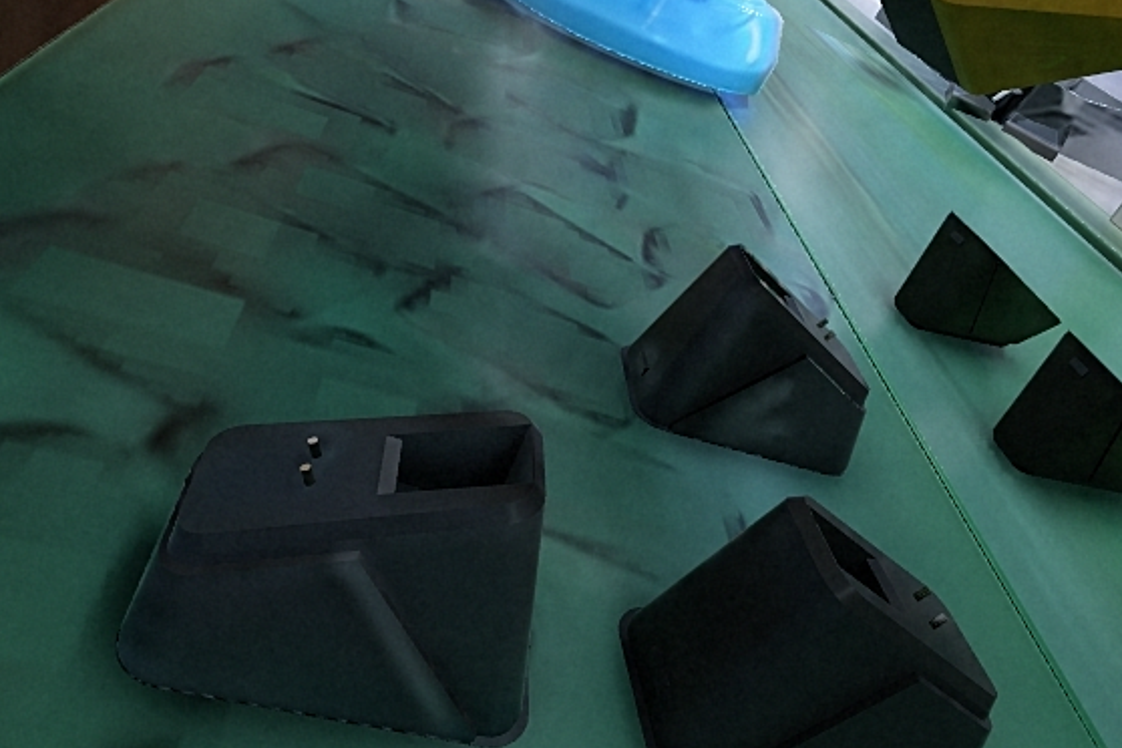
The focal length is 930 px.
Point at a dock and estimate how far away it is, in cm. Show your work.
Location: (248, 584)
Endpoints: (153, 551), (536, 582)
Size in pixels = sqrt((536 - 153)^2 + (582 - 551)^2) = 384 px
Real size: about 5.7 cm
Depth = focal length * real size / size in pixels = 930 * 5.7 / 384 = 13.8 cm
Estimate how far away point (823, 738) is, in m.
0.16
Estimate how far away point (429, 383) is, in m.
0.23
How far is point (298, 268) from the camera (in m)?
0.25
